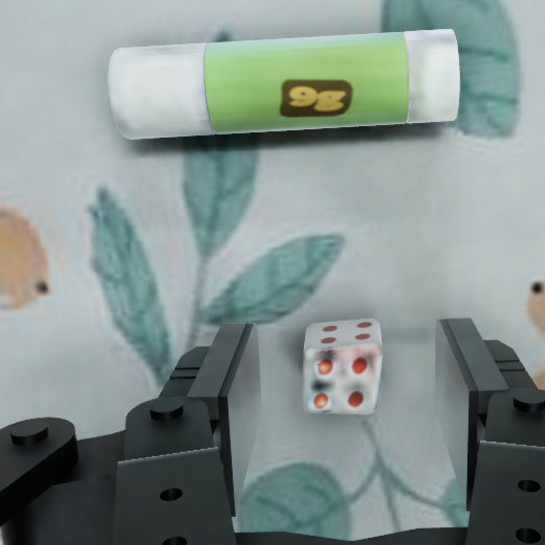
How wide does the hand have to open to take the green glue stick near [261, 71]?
1.7 cm.
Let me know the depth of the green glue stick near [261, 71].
14.0 cm.
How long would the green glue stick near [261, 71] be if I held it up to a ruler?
4.8 cm.
